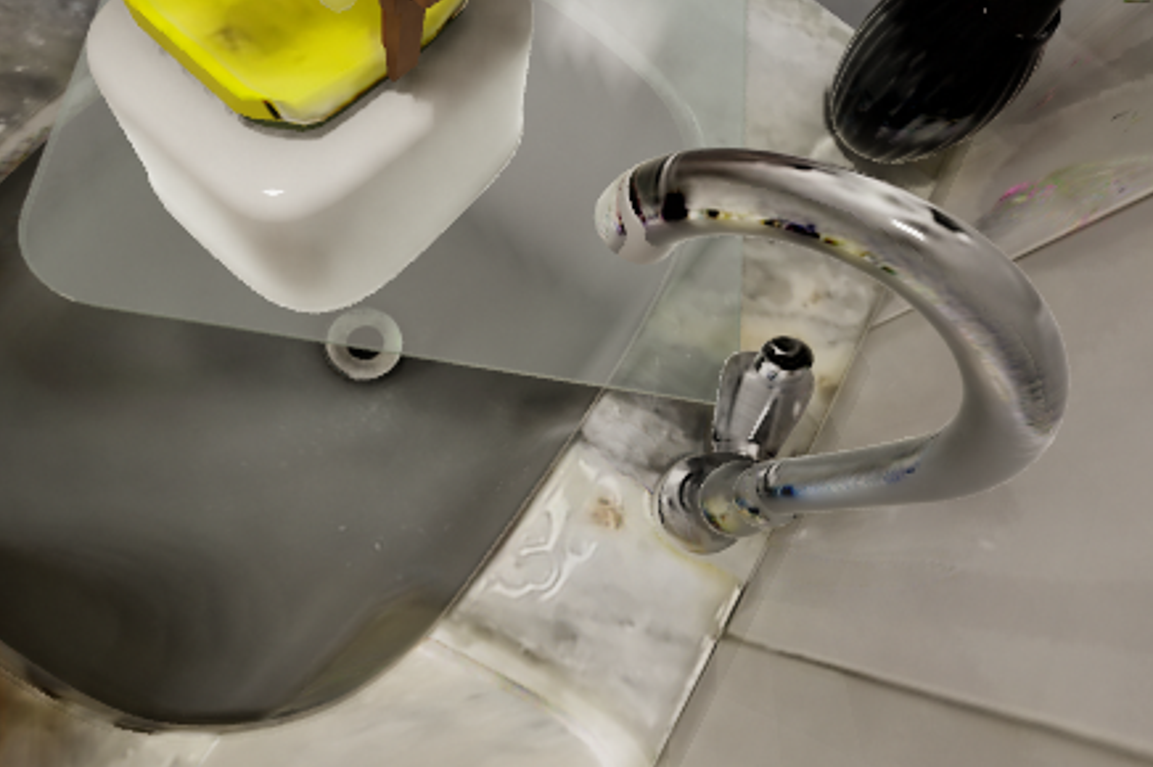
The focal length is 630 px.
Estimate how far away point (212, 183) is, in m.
0.233
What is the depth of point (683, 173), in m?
0.157
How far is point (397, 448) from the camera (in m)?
0.455
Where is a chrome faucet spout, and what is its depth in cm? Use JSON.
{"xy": [1003, 384], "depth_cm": 13.6}
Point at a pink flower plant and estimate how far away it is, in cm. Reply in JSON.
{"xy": [993, 38], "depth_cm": 31.5}
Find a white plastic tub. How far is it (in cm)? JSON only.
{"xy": [347, 210], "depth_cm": 25.6}
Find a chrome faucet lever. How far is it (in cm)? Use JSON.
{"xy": [749, 390], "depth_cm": 29.7}
